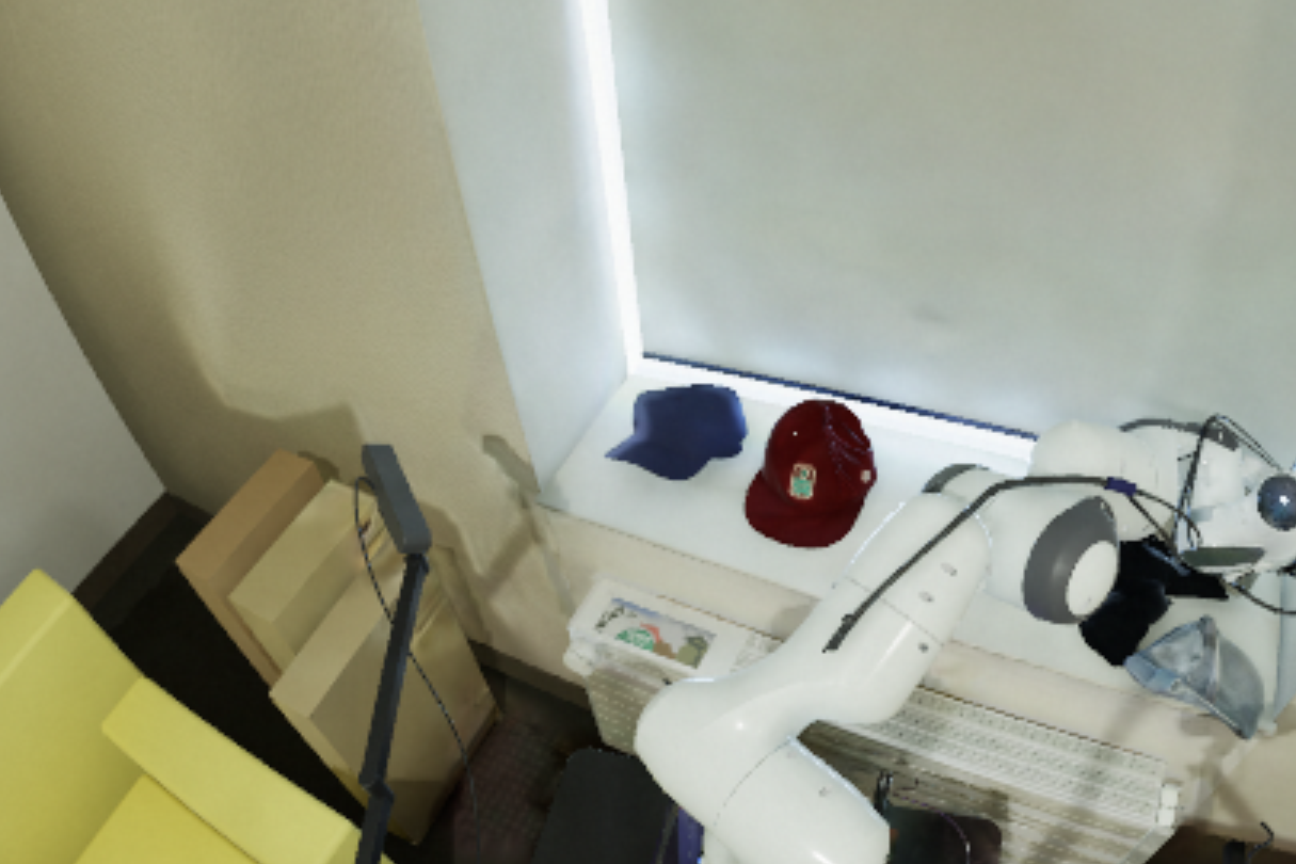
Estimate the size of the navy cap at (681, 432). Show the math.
Physical span ≈ 20.0 cm
Edges: (634, 432), (748, 432)
Span in pixels = 748 - 634 = 114 px
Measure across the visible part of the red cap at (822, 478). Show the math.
Physical span ≈ 17.8 cm
Edges: (765, 450), (863, 499)
Span in pixels = √((863 - 765)² + (499 - 450)²) = 110 px
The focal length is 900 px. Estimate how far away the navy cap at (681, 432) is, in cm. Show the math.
Depth = focal length · physical span / span in pixels = 900 · 20.0 / 114 = 157.9 cm
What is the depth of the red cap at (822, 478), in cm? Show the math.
Depth = focal length · physical span / span in pixels = 900 · 17.8 / 110 = 145.6 cm
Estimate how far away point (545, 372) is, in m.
1.42
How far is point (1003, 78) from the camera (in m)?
1.07
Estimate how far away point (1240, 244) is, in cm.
107.4
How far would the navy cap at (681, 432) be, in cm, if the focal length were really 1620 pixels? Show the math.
Depth = focal length · physical span / span in pixels = 1620 · 20.0 / 114 = 284.2 cm
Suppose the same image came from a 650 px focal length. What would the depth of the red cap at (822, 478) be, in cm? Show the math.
Depth = focal length · physical span / span in pixels = 650 · 17.8 / 110 = 105.2 cm
